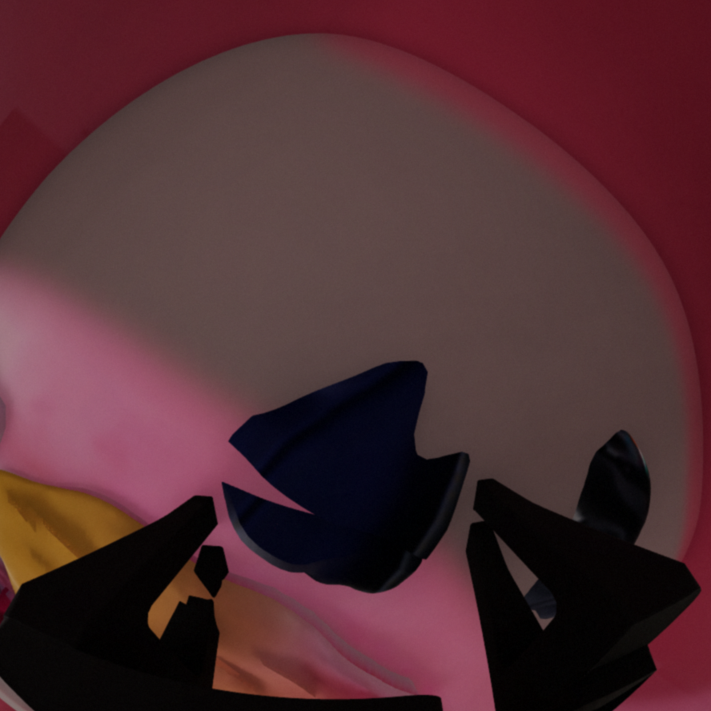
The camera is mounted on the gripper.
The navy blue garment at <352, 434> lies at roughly 0.077 m from the camera.
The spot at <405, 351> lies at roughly 0.087 m from the camera.
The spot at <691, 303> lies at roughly 0.087 m from the camera.
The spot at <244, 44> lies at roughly 0.067 m from the camera.
